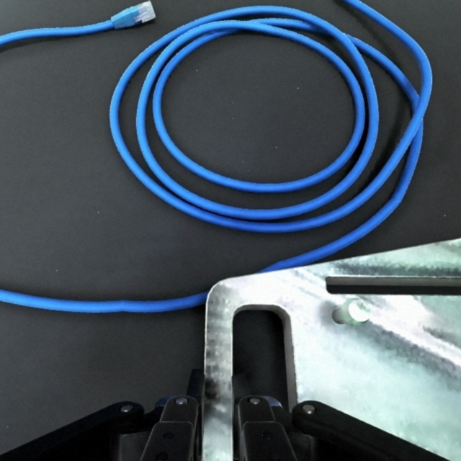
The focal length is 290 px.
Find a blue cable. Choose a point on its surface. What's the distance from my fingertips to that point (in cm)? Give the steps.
Where the fingertips would meet: at (218, 390), depth ≈ 14.9 cm
Blue cable: at (415, 101), depth ≈ 23.2 cm
Forward = object depth − fingertip depth = 23.2 − 14.9 = 8.3 cm
Right of the fingertips ≈ 15.6 cm
Down from the fingertips ≈ -18.3 cm
Distance = √(forward² + right² + down²) = √(8.3² + 15.6² + (-18.3)²) = 25.4 cm
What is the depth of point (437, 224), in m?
0.198
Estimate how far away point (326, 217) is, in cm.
19.0
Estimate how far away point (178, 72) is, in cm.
25.5
